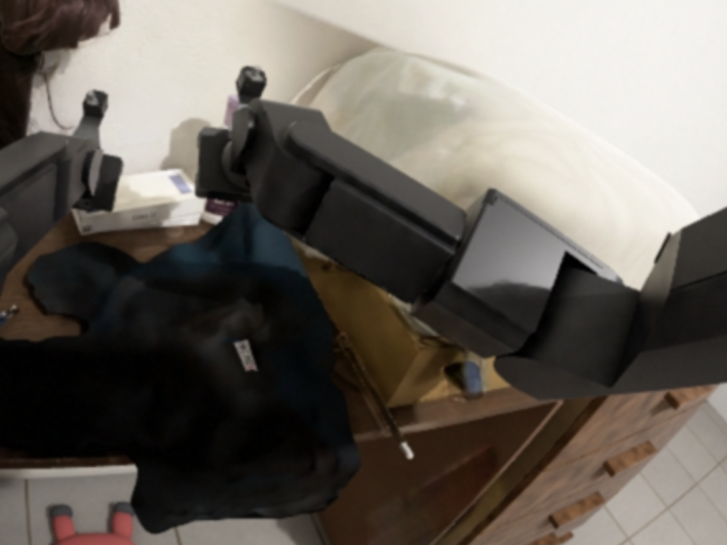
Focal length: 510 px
Operator: I'd like the distance from the camera to the black jacket seen at (x=237, y=358).
Robot: around 15.7 inches
Operator: I'd like the distance from the camera to the thin rod seen at (x=343, y=342).
Robot: around 22.7 inches
Operator: I'd like the distance from the camera to pixel (x=176, y=516).
Robot: around 13.2 inches
Operator: I'd like the distance from the camera to pixel (x=53, y=418).
Robot: around 13.2 inches
Operator: I'd like the distance from the camera to pixel (x=512, y=260).
Robot: around 14.3 inches
Operator: I'd like the distance from the camera to pixel (x=272, y=400).
Robot: around 16.5 inches
